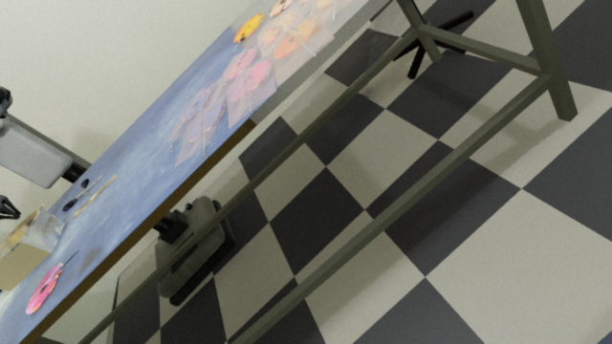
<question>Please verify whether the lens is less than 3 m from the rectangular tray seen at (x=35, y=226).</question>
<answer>yes</answer>
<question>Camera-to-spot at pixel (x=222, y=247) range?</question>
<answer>Around 1.99 m.</answer>
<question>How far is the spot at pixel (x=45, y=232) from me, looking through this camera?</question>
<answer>About 1.26 m from the camera.</answer>
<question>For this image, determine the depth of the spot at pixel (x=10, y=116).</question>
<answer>Approximately 1.69 m.</answer>
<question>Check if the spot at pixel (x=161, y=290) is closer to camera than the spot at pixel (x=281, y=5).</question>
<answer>no</answer>
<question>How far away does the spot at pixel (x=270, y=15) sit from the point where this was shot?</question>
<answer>Maybe 1.24 m.</answer>
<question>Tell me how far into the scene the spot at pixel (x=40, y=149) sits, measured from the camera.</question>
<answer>Its depth is about 1.61 m.</answer>
